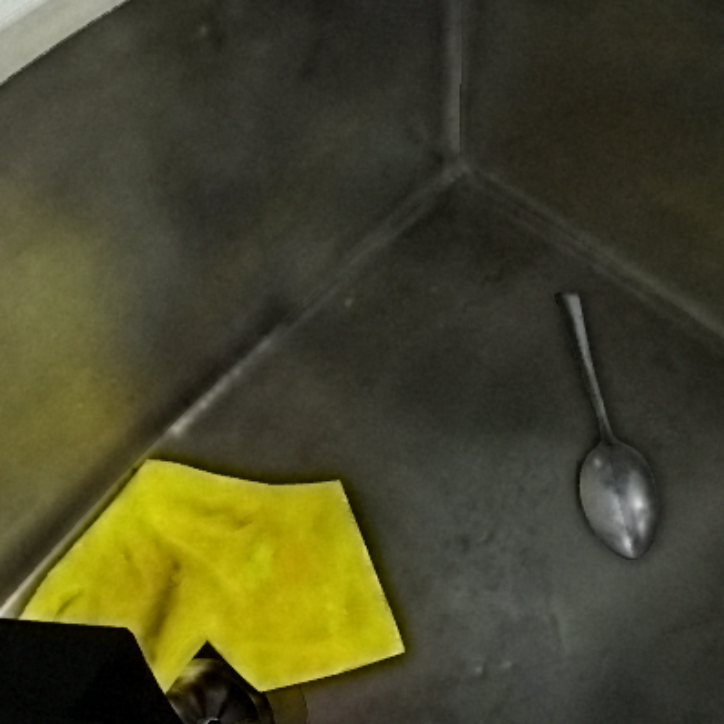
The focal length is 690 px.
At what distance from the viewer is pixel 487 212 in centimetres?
42.5

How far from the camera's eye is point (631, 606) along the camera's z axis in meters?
0.295

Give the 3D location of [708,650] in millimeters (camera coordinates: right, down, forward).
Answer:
(166, 132, 277)

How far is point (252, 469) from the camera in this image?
35.1 cm

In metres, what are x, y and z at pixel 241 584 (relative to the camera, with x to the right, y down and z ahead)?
(-0.059, 0.105, 0.315)

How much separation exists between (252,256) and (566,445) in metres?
0.186

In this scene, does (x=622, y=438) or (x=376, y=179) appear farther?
(x=376, y=179)

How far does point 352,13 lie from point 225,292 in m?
0.150

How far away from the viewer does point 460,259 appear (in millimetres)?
408

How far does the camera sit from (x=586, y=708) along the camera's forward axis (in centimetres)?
27.2

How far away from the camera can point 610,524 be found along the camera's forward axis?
12.19 inches

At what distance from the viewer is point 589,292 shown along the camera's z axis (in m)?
0.387

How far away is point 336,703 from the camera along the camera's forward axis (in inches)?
11.36

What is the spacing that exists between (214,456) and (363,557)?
0.098m

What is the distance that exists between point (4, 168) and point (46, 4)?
0.192ft

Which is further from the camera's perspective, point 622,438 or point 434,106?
point 434,106

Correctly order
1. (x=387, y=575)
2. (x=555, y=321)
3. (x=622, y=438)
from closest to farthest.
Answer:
(x=387, y=575) → (x=622, y=438) → (x=555, y=321)
